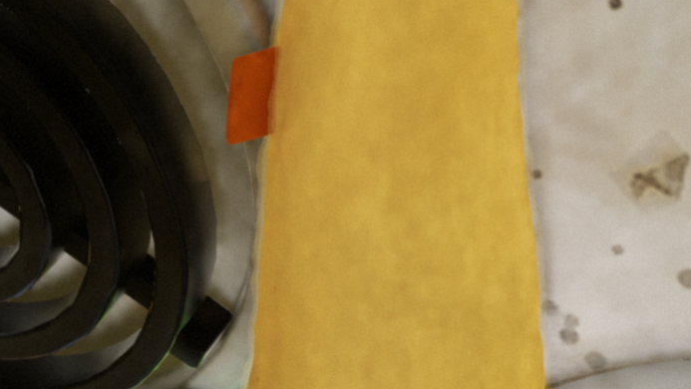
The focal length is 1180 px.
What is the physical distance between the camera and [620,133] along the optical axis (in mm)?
150

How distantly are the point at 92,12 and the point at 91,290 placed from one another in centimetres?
4.5

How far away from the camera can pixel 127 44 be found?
0.526ft

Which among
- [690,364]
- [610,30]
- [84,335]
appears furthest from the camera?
[84,335]

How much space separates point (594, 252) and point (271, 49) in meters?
0.061

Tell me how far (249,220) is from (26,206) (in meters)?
0.033

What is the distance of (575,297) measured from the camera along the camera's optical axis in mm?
167

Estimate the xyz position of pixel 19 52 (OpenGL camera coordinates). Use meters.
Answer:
(-0.044, 0.019, -0.162)

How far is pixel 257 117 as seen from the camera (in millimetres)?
126

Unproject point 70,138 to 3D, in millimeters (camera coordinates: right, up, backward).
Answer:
(-38, 8, -164)

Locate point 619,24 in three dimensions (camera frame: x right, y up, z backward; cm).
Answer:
(3.3, 2.0, -14.3)

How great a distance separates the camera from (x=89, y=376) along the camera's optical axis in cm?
19.3

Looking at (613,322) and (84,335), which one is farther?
(84,335)

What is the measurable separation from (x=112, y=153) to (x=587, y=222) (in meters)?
0.067

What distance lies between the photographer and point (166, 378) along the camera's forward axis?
20.1 centimetres

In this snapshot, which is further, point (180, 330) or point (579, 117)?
point (180, 330)

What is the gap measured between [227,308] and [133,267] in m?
0.017

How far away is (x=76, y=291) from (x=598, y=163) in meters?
0.090

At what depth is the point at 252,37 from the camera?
0.154m

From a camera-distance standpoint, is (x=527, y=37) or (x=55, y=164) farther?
(x=55, y=164)

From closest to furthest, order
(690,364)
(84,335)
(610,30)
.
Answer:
(610,30) < (690,364) < (84,335)

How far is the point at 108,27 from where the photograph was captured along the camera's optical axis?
0.521ft

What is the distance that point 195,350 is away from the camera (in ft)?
0.590
